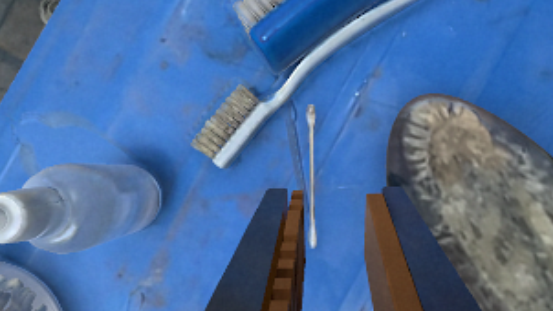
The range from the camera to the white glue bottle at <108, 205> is 14.6 centimetres.
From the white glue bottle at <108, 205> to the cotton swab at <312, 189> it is 8.7 centimetres.
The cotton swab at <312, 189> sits 18.2 centimetres from the camera.
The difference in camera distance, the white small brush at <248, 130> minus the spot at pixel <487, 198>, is 4.3 centimetres.
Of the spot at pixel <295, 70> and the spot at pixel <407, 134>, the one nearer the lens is the spot at pixel <407, 134>.
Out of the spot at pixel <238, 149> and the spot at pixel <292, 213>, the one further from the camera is the spot at pixel <238, 149>.
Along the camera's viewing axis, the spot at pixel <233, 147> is 18.1 centimetres out.
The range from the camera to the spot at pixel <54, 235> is 13.8 centimetres.
